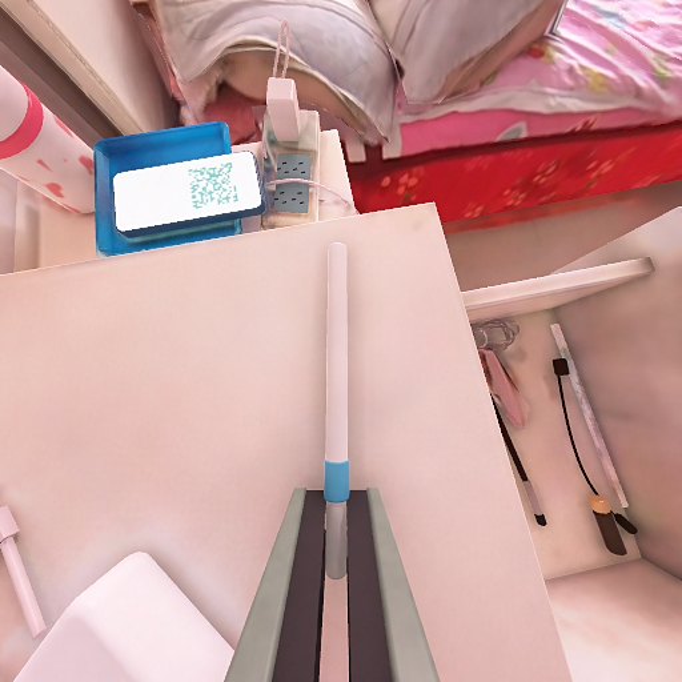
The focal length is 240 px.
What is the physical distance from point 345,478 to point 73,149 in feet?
1.380

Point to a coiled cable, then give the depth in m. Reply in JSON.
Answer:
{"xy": [505, 327], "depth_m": 0.257}

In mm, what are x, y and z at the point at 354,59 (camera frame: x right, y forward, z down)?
(22, 374, -437)

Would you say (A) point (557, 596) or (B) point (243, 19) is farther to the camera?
(B) point (243, 19)

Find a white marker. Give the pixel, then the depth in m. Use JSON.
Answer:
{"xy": [335, 564], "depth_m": 0.079}

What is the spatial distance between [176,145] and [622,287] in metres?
0.470

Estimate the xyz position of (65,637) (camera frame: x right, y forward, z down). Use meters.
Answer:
(-0.085, 0.074, 0.091)

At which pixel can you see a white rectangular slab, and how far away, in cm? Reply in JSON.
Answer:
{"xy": [157, 199], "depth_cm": 24.7}

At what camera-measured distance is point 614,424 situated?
0.751 feet

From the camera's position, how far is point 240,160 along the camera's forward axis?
255mm

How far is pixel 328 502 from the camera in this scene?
0.084 meters

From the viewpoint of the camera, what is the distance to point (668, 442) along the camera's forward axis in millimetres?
193

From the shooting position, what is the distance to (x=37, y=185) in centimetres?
25.7

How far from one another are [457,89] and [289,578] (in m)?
0.708

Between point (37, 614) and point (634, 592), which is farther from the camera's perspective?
point (634, 592)

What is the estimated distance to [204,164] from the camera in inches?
10.02

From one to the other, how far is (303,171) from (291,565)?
0.336 meters

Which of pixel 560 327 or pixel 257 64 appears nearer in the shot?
pixel 560 327

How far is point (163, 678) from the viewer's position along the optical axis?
75mm

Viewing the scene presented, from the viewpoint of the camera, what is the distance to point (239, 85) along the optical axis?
362 millimetres
